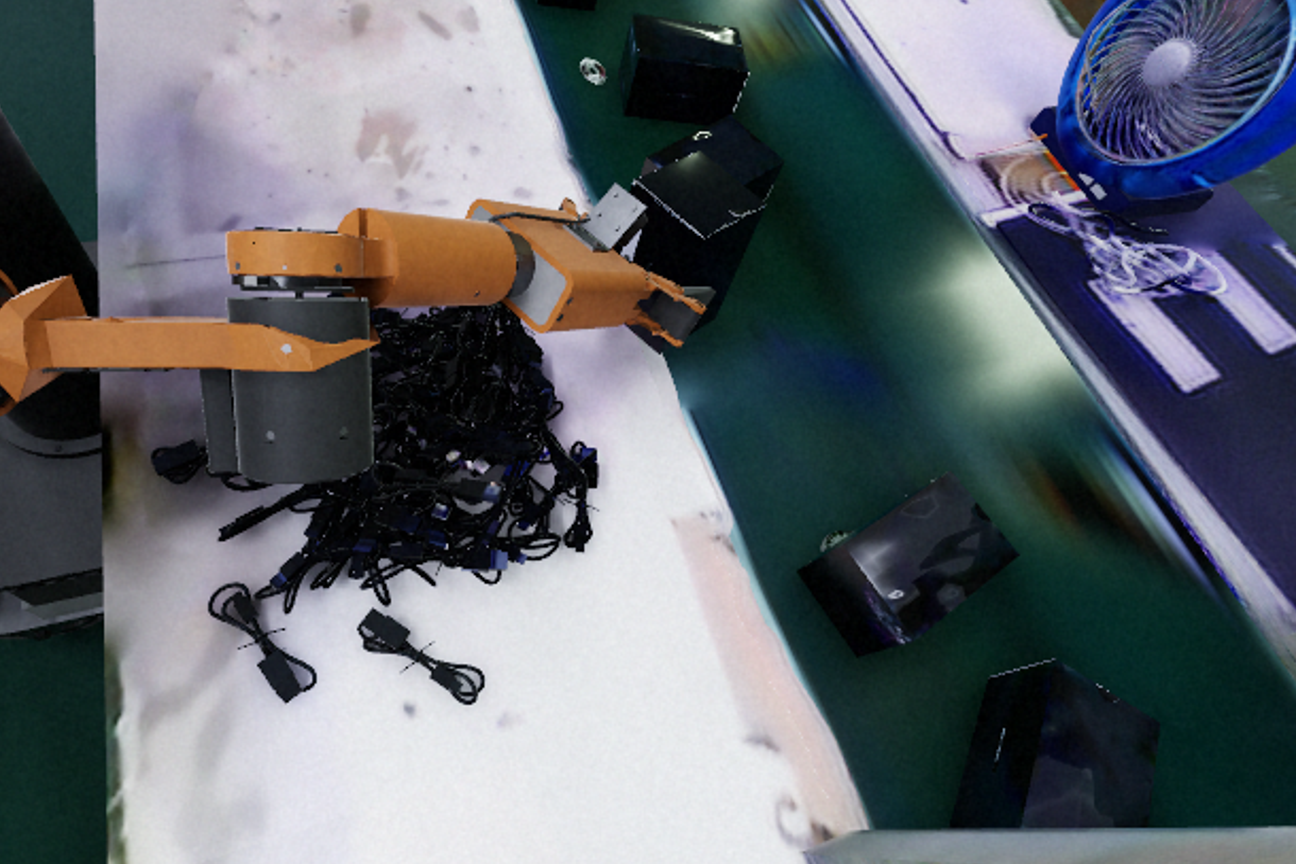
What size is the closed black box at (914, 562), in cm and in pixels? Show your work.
Actual span ≈ 13.2 cm
Edges: (832, 621), (985, 513)
Apparent span = √((985 − 832)² + (621 − 513)²) = 187 px
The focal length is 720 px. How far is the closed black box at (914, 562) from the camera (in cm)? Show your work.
Depth = focal length × actual span / apparent span = 720 × 13.2 / 187 = 50.8 cm
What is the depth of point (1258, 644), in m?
0.586
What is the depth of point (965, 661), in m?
0.533
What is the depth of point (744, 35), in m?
0.883
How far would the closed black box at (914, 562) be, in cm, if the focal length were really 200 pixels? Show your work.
Depth = focal length × actual span / apparent span = 200 × 13.2 / 187 = 14.1 cm
